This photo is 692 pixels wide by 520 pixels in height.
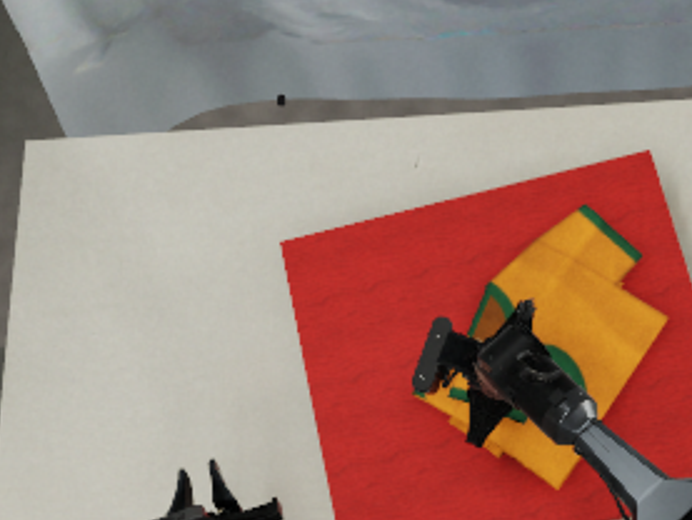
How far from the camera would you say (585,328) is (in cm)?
188.1

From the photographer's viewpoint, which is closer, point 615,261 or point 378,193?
point 615,261

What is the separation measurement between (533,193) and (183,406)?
0.515 m

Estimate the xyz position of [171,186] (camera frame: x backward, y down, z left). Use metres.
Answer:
(-2.140, -0.099, 0.235)

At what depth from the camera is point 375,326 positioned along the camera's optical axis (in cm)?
193.7

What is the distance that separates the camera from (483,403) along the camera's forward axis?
1716 millimetres

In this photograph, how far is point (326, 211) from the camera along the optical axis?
2.091m

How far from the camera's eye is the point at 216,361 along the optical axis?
2.039 metres

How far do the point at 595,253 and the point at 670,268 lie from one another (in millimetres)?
91

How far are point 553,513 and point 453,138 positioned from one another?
538mm

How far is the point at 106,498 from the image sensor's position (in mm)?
1995

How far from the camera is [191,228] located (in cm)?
211.3

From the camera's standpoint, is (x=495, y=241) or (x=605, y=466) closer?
(x=605, y=466)

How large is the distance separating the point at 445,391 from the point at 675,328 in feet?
0.926

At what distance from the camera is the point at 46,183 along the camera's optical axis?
2.171m

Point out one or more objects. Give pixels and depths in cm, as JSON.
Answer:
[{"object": "red rectangular slab", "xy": [453, 496], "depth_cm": 184.7}]

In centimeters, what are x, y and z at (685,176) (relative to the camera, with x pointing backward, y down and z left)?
(-203.1, -10.7, -43.6)

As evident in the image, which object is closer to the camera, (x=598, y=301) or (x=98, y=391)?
(x=598, y=301)
